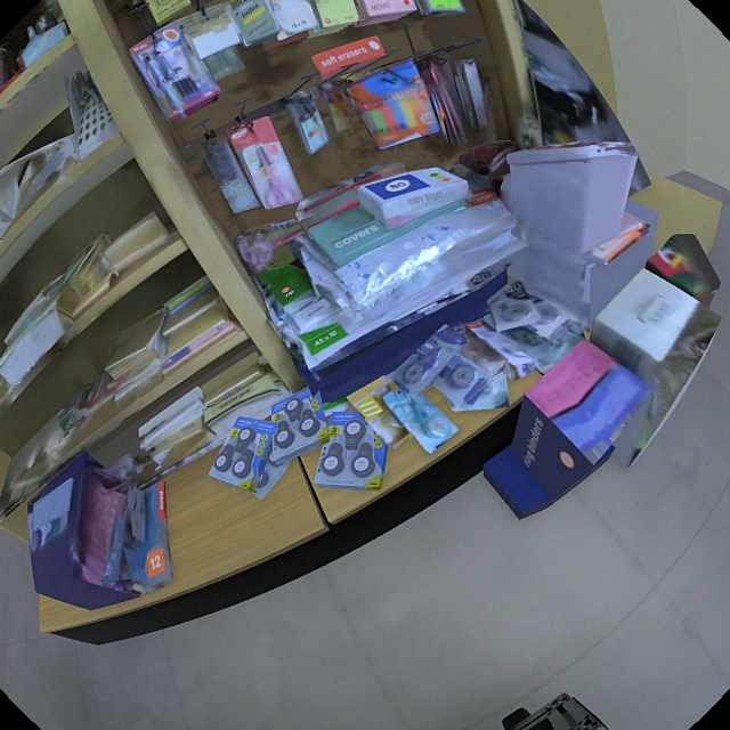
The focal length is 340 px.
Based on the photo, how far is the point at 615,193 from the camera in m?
0.460

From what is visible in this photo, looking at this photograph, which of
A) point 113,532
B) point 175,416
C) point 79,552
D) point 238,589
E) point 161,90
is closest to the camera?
point 161,90

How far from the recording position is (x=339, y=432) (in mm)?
655

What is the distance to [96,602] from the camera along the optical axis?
47.8cm

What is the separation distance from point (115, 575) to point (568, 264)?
1153 mm

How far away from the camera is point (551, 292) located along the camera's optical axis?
2.300 feet

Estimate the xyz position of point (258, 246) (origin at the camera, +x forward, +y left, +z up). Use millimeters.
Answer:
(731, 251, 278)

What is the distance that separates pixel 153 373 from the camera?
0.637 meters

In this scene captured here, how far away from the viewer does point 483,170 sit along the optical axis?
2.081 ft

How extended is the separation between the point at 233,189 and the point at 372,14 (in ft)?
1.556

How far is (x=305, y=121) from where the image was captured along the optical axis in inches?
21.91

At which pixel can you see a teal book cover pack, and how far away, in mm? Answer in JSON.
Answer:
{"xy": [331, 233], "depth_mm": 707}

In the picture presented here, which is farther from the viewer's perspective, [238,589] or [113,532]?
[238,589]

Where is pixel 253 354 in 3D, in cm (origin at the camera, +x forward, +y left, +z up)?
(81.4, 28.0, 2.7)

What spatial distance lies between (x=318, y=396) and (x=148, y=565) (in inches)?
22.67

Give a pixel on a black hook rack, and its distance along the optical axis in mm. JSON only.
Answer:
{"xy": [270, 110], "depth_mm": 577}

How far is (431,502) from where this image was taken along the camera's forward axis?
2.417ft

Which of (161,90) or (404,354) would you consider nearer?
(161,90)

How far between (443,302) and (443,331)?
0.084 metres
